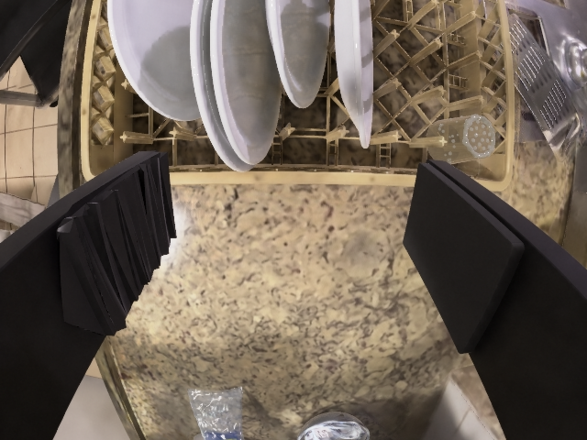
**What's the as-the-crow-flies distance from the white plate located at (293, 53) to the beige dish rack located at (114, 153)? No need to be exact. Answer in a sentence.**
The straight-line distance between the white plate located at (293, 53) and the beige dish rack located at (114, 153) is 0.24 m.

**Which of the beige dish rack located at (114, 153) and the white plate located at (293, 53) is the camera farther from? Answer in a sentence.**
Between the white plate located at (293, 53) and the beige dish rack located at (114, 153), the one that lies farther from the camera is the beige dish rack.

**When you look at this photo, can you tell me which of the two, the spot at pixel (121, 121) or the spot at pixel (356, 273), is positioned farther away from the camera that took it? Answer in a sentence.**
Measured from the camera, the farther of the spot at pixel (121, 121) and the spot at pixel (356, 273) is the spot at pixel (356, 273).

**I need the actual distance from the slotted metal plate located at (555, 134) to the spot at pixel (456, 351), not the on-screen one. No need to be exact. Answer in a sentence.**
From the slotted metal plate located at (555, 134) to the spot at pixel (456, 351) it is 0.44 m.

**Please tell me the depth of the spot at pixel (493, 401) as seen from the camera. No need to be exact. Answer in a sentence.**
From the viewpoint of this photo, the spot at pixel (493, 401) is 0.04 m away.

